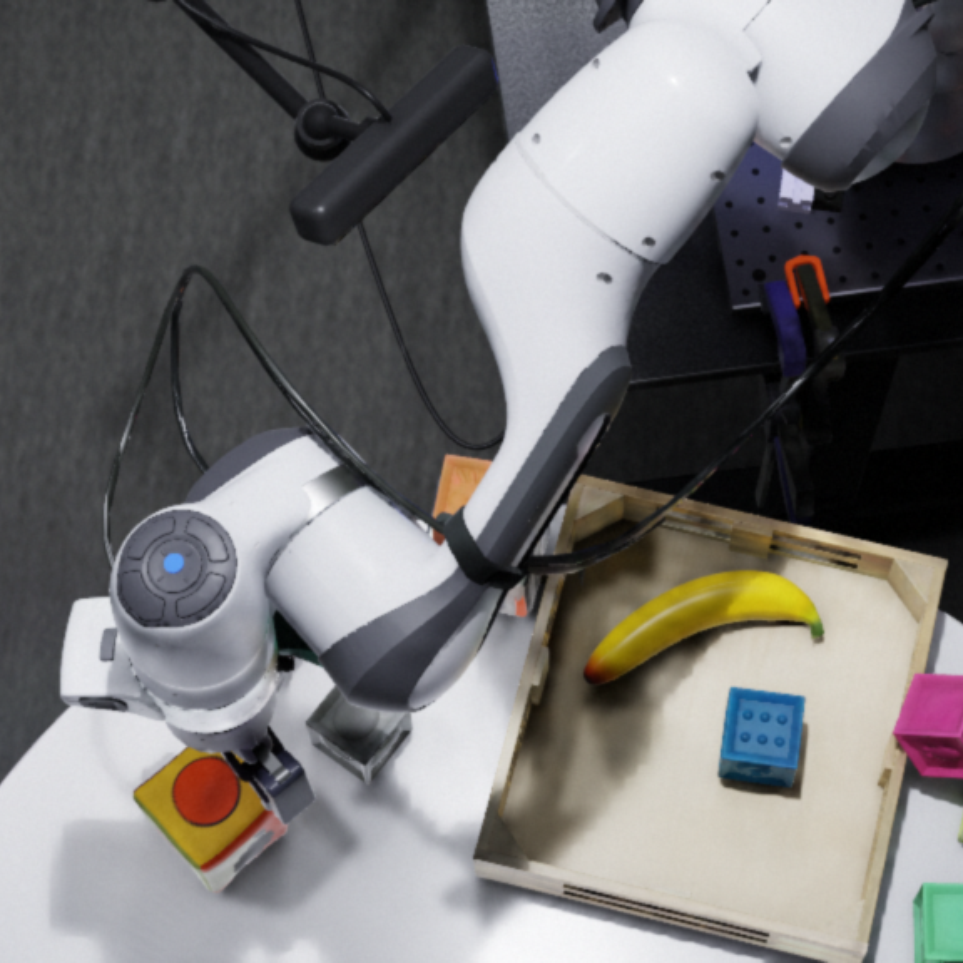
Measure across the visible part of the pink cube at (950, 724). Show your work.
Physical span ≈ 7.4 cm
Edge pixels: (947, 777), (953, 675)
Span in pixels = √((953 - 947)² + (777 - 675)²) = 102 px
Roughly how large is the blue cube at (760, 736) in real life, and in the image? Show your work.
Physical span ≈ 5.6 cm
Edge pixels: (722, 732), (800, 742)
Span in pixels = √((800 - 722)² + (742 - 732)²) = 79 px
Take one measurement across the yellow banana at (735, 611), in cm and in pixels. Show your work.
Physical span ≈ 15.6 cm
Edge pixels: (602, 641), (808, 596)
Span in pixels = √((808 - 602)² + (641 - 596)²) = 211 px
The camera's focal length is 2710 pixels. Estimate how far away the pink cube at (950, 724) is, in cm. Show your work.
Distance = focal length × physical span / span in pixels = 2710 × 7.4 / 102 = 196.6 cm
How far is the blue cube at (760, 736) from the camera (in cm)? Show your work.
Distance = focal length × physical span / span in pixels = 2710 × 5.6 / 79 = 192.1 cm
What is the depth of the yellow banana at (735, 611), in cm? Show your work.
Distance = focal length × physical span / span in pixels = 2710 × 15.6 / 211 = 200.4 cm
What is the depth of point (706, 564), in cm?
203.0
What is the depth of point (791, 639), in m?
2.008
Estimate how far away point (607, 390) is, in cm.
150.4
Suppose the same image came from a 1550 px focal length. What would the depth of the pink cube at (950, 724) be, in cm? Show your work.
Distance = focal length × physical span / span in pixels = 1550 × 7.4 / 102 = 112.5 cm
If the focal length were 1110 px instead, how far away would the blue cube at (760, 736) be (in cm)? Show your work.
Distance = focal length × physical span / span in pixels = 1110 × 5.6 / 79 = 78.7 cm
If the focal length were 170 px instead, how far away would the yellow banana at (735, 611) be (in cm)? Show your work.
Distance = focal length × physical span / span in pixels = 170 × 15.6 / 211 = 12.6 cm
